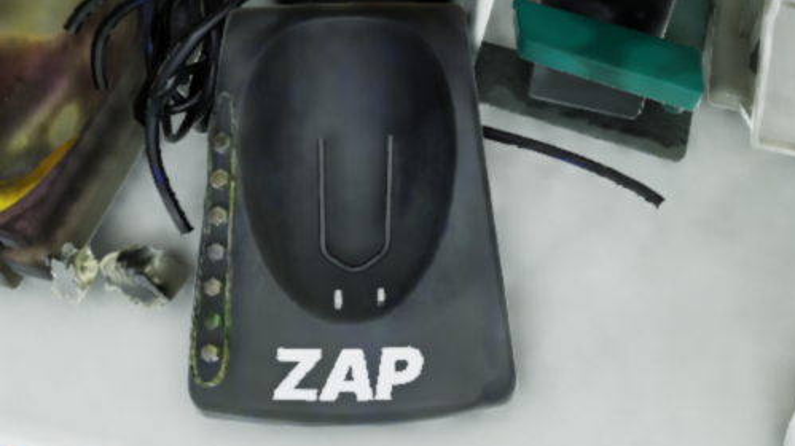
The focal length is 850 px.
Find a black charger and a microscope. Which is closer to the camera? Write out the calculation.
Black charger: at (348, 252), depth ≈ 23.3 cm
Microscope: at (615, 67), depth ≈ 26.3 cm
Compare the depths: 23.3 < 26.3
Answer: black charger
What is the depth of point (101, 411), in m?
0.229
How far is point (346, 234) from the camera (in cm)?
23.3
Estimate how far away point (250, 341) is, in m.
0.221
